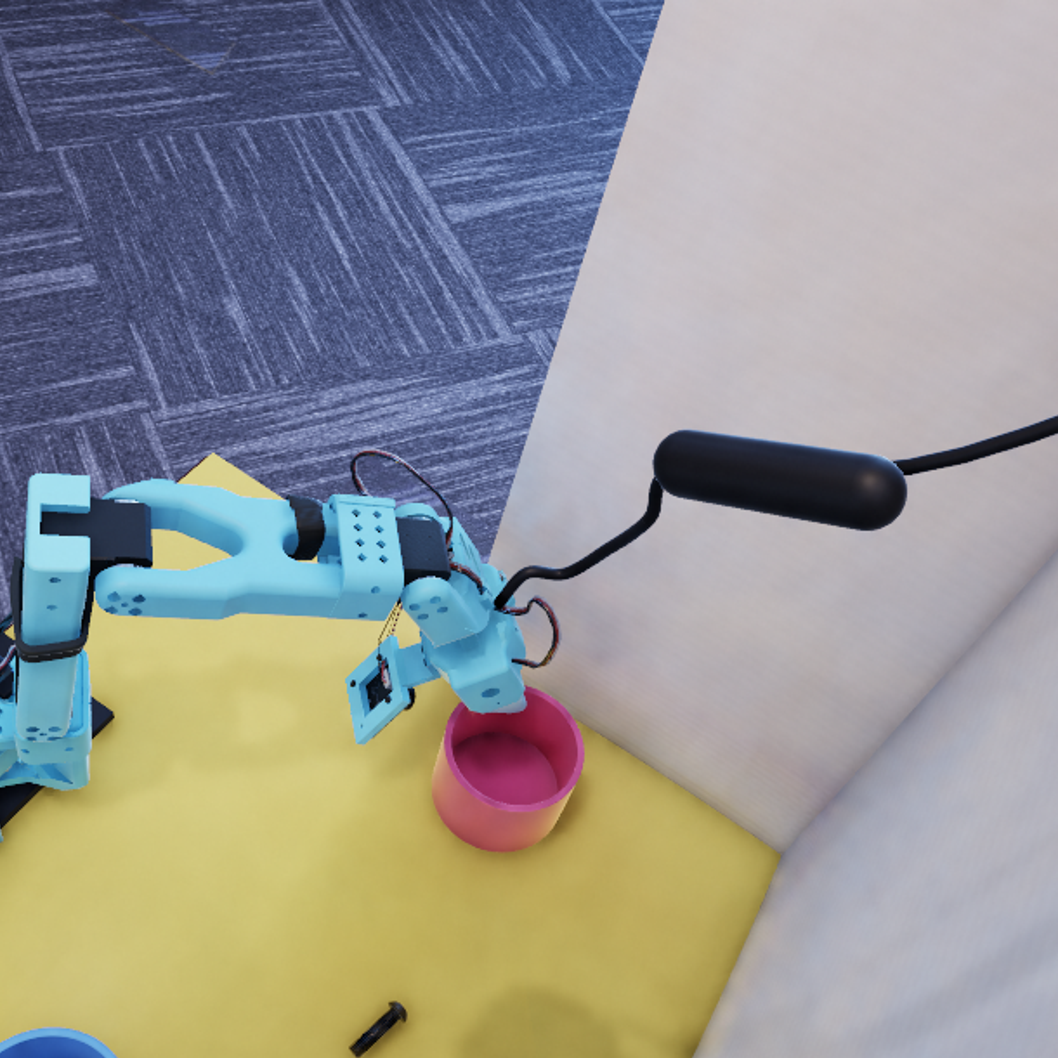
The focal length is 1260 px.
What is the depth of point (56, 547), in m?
0.514
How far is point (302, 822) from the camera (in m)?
0.724
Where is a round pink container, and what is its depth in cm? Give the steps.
Location: (483, 779)
Endpoints: (466, 842), (541, 692)
Size in the image = √((541 - 466)² + (842 - 692)²) = 168 px
Real size ≈ 9.7 cm
Depth = focal length × real size / size in the image = 1260 × 9.7 / 168 = 72.8 cm
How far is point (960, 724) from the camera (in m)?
0.517
